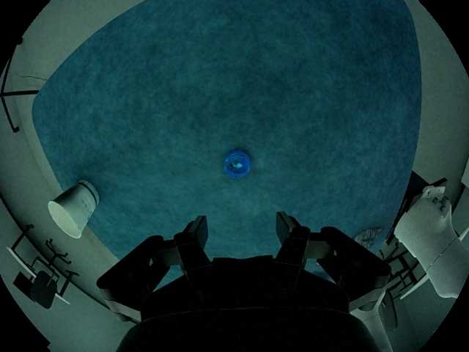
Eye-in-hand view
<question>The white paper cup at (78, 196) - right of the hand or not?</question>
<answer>No</answer>
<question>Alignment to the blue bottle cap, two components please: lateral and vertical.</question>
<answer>Left: 0.6 cm, then up: 4.3 cm</answer>
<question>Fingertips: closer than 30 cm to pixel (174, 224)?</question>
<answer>Yes</answer>
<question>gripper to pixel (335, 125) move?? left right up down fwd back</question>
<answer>Right: 11.7 cm, then up: 9.9 cm, then forward: 5.0 cm</answer>
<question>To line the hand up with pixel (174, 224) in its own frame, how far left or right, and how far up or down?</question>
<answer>Left: 10.4 cm, then down: 4.9 cm</answer>
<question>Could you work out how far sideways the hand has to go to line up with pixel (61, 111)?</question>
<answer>Left: 26.9 cm</answer>
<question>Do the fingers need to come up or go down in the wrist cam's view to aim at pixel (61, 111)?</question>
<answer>Up</answer>
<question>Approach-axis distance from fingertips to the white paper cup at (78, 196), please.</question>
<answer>3.5 cm</answer>
